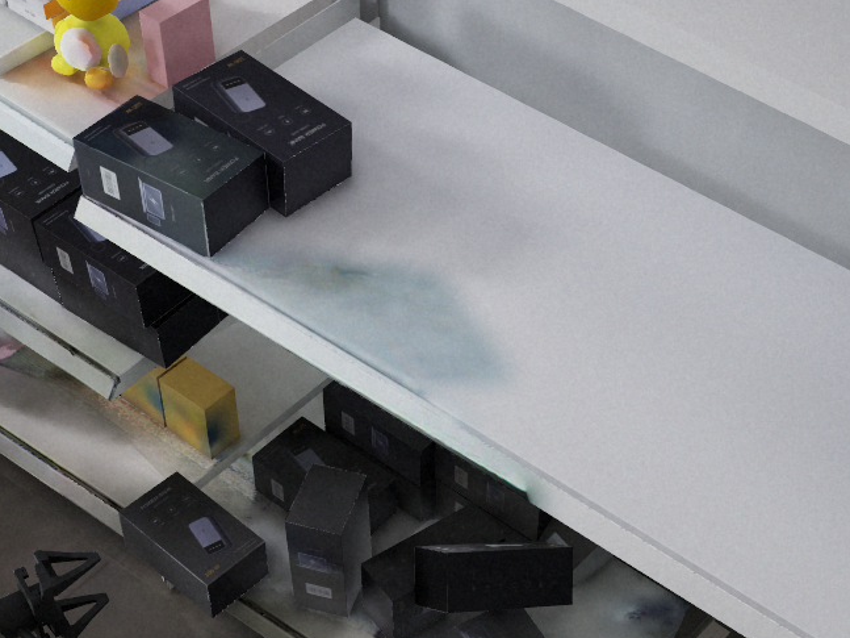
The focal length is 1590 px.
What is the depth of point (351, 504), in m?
2.033
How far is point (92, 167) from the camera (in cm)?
171.0
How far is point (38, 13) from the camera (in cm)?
183.3
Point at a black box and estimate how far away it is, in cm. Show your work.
Pixel: (129, 149)
Edge pixels: (85, 129), (259, 216)
Apparent size = √((259 − 85)² + (216 − 129)²) = 195 px
Real size ≈ 20.4 cm
Depth = focal length × real size / apparent size = 1590 × 20.4 / 195 = 166.3 cm
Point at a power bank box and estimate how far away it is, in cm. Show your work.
Pixel: (223, 555)
Edge pixels: (140, 497), (249, 589)
Apparent size = √((249 − 140)² + (589 − 497)²) = 143 px
Real size ≈ 19.4 cm
Depth = focal length × real size / apparent size = 1590 × 19.4 / 143 = 215.7 cm
